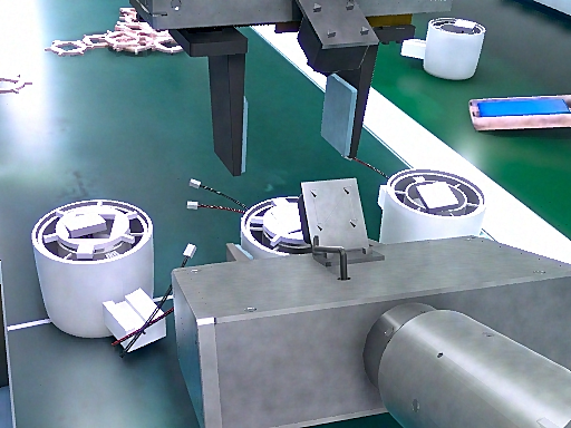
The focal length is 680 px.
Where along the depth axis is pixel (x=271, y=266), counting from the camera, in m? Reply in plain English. From the lens, pixel (x=271, y=266) is about 0.297 meters away.
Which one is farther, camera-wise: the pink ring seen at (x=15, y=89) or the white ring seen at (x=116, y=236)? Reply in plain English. Between the pink ring seen at (x=15, y=89) and the white ring seen at (x=116, y=236), the object deeper in the scene is the pink ring.
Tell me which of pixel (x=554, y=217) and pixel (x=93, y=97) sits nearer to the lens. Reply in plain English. Between pixel (x=554, y=217) and pixel (x=93, y=97), the one that comes first in depth is pixel (x=554, y=217).
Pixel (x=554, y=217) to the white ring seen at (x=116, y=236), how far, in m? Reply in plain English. The vector from pixel (x=554, y=217) to the white ring seen at (x=116, y=236) has a length of 0.339 meters.
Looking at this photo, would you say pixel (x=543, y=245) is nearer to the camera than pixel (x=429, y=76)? Yes
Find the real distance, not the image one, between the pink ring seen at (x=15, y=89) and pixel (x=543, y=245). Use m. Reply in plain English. The 3D distance between the pink ring seen at (x=15, y=89) and pixel (x=543, y=245) comes to 0.483 meters.
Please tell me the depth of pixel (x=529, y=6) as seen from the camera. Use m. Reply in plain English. Pixel (x=529, y=6) appears at a camera distance of 1.069 meters.
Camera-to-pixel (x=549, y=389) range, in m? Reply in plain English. In this image, the depth of pixel (x=549, y=389) is roughly 0.161 meters.
